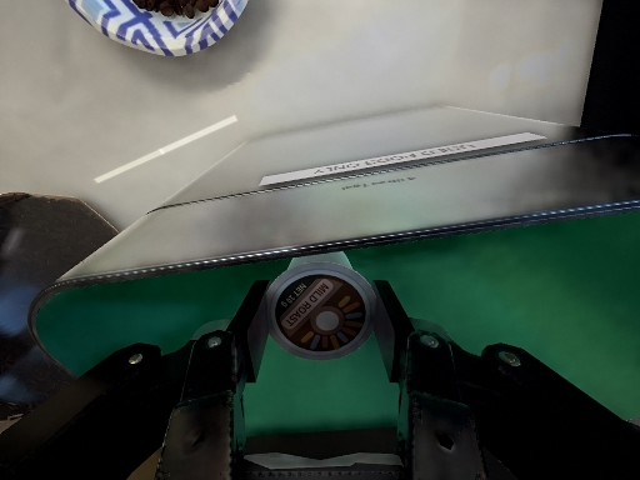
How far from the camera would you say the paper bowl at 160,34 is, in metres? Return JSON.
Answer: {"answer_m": 0.181}
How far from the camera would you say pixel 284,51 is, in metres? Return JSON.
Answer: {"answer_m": 0.211}
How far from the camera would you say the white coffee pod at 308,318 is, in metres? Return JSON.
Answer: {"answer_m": 0.108}
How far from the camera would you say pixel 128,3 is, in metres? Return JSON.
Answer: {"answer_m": 0.185}
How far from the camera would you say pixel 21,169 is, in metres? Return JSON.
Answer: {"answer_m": 0.266}
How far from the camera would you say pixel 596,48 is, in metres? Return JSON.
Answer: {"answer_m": 0.205}
